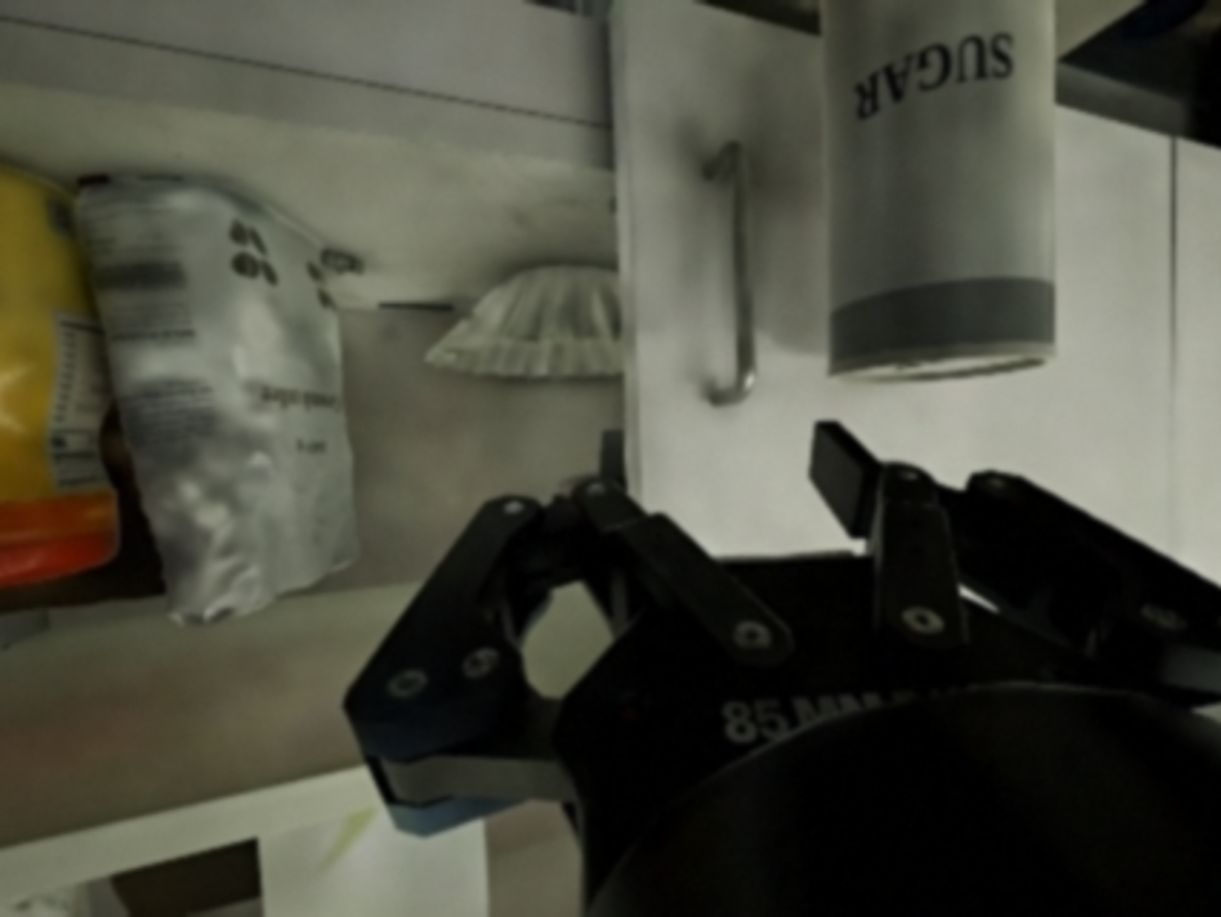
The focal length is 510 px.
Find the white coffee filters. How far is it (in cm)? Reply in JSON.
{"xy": [574, 299], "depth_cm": 34.2}
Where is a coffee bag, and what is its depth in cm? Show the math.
Position in the image: (222, 345)
Opposite edges: (187, 178), (280, 592)
Size in the image = √((280 - 187)² + (592 - 178)²) = 424 px
Actual size ≈ 19.4 cm
Depth = focal length × actual size / size in the image = 510 × 19.4 / 424 = 23.3 cm
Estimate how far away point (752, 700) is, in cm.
7.0
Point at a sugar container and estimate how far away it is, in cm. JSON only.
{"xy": [970, 81], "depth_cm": 15.8}
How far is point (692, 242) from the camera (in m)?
0.228
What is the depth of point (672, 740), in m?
0.065
